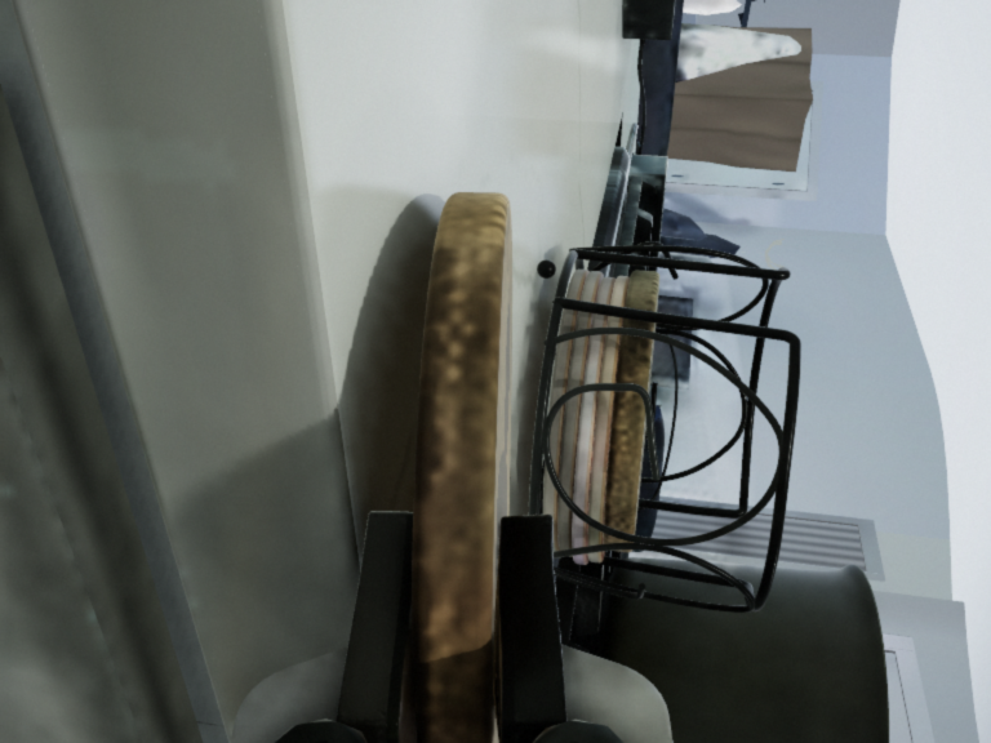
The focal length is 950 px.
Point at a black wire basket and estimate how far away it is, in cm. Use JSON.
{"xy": [791, 410], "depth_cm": 27.0}
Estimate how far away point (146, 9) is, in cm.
9.8
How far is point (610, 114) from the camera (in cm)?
59.5
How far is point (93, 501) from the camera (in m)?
0.183
